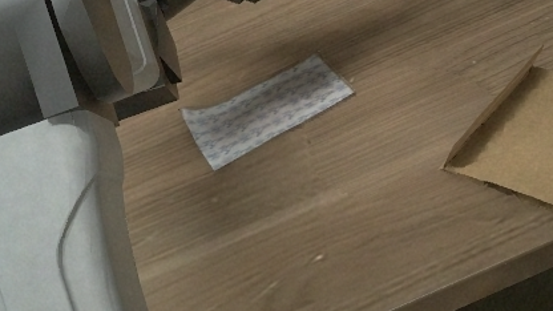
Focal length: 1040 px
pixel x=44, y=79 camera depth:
33.8cm
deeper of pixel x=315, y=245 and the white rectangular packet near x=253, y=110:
the white rectangular packet near x=253, y=110
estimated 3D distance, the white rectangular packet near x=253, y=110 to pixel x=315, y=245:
15.5cm
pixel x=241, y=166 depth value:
76.5cm
